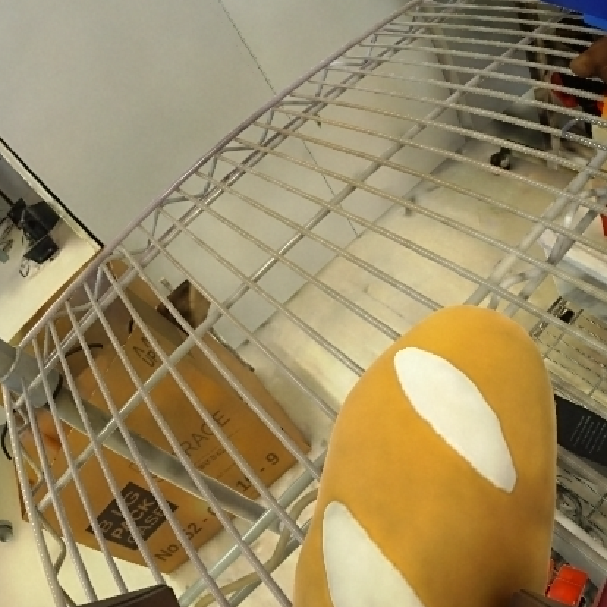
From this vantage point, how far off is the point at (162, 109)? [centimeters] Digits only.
94.5
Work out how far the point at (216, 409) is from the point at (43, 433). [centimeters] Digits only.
48.4
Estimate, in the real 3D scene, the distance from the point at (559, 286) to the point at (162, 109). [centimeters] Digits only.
80.7
